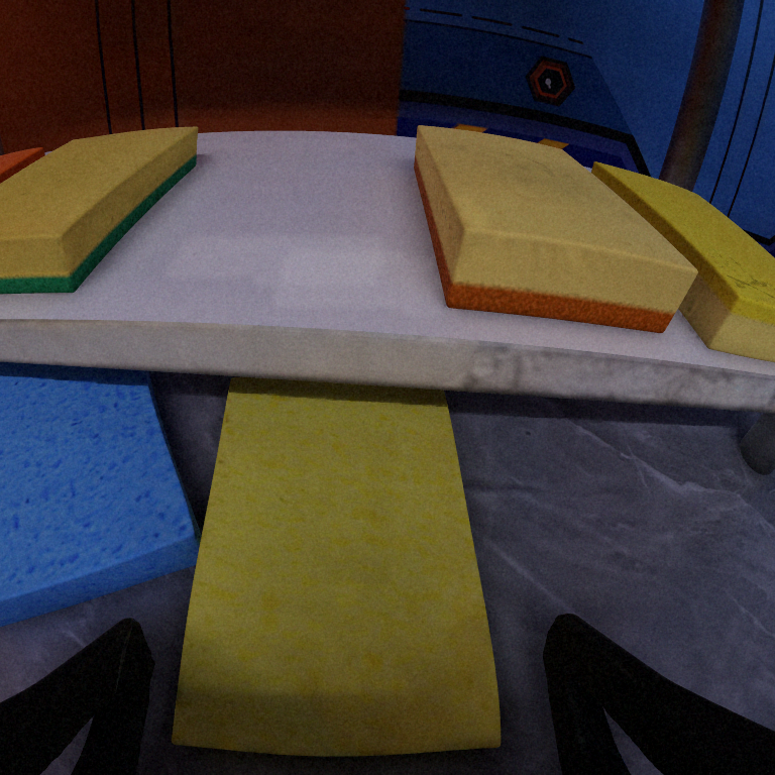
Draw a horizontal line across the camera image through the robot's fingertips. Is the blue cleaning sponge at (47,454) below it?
Nope.
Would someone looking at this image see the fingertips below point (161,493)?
Yep.
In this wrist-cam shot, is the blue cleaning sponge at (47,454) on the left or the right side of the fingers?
My answer: left.
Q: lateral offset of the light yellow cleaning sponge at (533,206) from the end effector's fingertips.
For the light yellow cleaning sponge at (533,206): 0.050 m right.
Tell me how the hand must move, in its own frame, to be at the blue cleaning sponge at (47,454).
The fingertips will meet the blue cleaning sponge at (47,454) after a gripper-frame move of 0.098 m left, 0.019 m up and 0.052 m forward.
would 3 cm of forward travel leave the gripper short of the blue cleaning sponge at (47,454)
yep
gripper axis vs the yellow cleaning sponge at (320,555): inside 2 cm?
yep
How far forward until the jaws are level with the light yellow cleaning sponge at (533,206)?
Roughly 0.057 m ahead of the tips.
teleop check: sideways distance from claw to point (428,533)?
From here, 0.022 m right.
